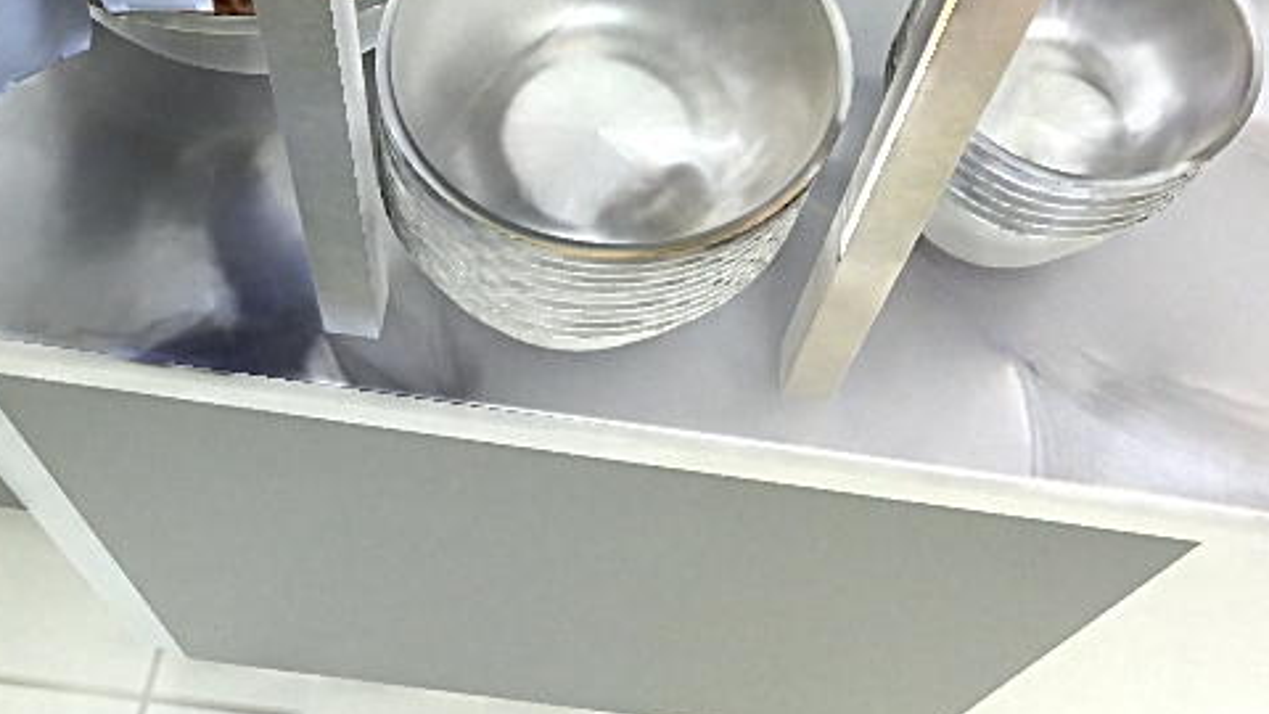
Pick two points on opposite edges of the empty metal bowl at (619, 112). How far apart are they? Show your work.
Physical span ≈ 16.9 cm
Edge pixels: (376, 66), (853, 66)
Span in pixels = 853 - 376 = 477 px
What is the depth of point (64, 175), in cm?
64.1
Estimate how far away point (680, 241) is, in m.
0.493
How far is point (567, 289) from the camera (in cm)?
51.3
